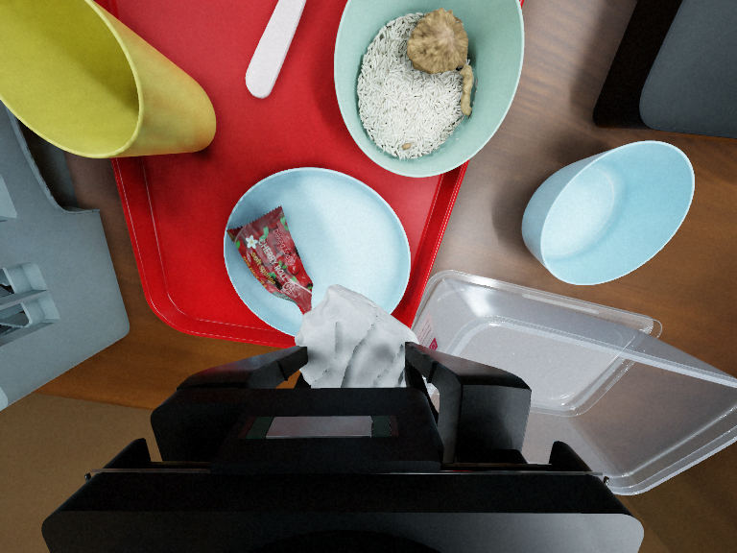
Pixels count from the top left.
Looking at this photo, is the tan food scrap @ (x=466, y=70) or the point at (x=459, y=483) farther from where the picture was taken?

tan food scrap @ (x=466, y=70)

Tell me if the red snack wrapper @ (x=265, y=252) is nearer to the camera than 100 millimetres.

No.

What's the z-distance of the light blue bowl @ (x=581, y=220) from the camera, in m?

0.231

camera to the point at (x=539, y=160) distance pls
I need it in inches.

8.3

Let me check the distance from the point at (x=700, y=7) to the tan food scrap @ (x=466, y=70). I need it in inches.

7.2

